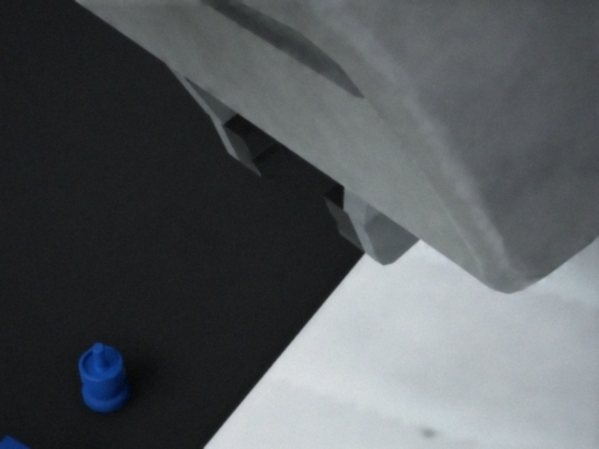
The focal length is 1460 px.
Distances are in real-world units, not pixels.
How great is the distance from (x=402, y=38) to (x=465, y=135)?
0.02 metres

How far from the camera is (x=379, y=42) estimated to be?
0.21 meters

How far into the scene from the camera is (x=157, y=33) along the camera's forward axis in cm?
31.7

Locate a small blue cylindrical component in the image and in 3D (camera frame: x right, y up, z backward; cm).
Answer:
[94, 368], at (-6.0, -4.2, -42.4)

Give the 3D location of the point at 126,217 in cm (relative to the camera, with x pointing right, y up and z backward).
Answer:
(-5.7, 0.2, -48.5)

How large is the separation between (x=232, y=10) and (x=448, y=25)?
0.222ft

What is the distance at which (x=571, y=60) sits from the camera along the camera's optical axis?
0.23m

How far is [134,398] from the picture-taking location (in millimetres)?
434

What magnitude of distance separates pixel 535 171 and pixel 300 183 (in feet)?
0.85

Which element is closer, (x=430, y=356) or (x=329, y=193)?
(x=329, y=193)

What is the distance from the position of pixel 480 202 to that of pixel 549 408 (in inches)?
7.93

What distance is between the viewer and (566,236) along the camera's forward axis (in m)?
0.25

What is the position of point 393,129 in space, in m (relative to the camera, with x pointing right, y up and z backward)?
(0.015, 0.015, -0.228)

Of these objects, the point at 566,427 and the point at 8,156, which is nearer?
the point at 566,427

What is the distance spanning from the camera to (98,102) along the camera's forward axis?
1.718ft

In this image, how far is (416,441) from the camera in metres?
0.41

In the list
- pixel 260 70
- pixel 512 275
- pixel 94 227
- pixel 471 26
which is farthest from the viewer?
pixel 94 227

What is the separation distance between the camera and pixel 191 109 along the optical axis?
520 millimetres
